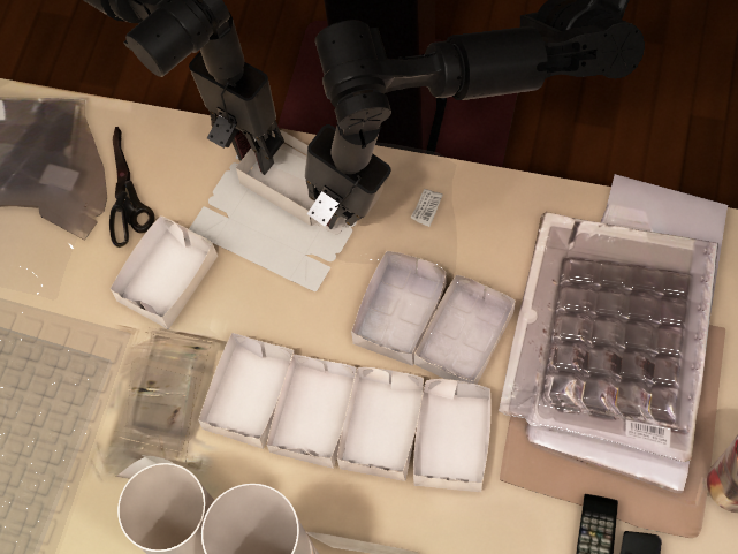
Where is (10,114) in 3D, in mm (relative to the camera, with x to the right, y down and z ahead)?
(-507, -230, 1744)

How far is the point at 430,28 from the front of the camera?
217.5 centimetres

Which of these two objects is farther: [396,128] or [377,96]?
[396,128]

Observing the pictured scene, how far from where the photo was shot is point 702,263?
1.580 m

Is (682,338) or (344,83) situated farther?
(682,338)

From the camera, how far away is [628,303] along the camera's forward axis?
61.07 inches

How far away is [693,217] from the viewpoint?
162.3 centimetres

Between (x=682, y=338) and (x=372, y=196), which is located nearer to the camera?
(x=372, y=196)

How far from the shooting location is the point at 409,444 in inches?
60.66

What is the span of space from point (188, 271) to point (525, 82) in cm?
55.1

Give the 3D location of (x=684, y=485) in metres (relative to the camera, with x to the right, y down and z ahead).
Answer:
(0.378, 0.249, 1.484)

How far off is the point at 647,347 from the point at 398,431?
32.5cm

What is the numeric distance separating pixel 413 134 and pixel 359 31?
105.6cm

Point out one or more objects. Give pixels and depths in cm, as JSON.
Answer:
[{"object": "open white box", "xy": [331, 385], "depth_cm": 157.5}, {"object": "clear plastic packaging", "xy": [167, 409], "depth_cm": 151.4}, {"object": "tall white cylinder", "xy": [261, 518], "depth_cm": 129.8}, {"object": "empty clear bag", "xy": [17, 243], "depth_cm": 163.7}]

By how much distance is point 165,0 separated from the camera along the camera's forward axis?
133.1cm

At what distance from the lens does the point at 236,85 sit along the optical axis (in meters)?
1.481

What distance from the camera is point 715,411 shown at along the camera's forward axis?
1531 mm

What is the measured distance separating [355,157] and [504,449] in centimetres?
42.5
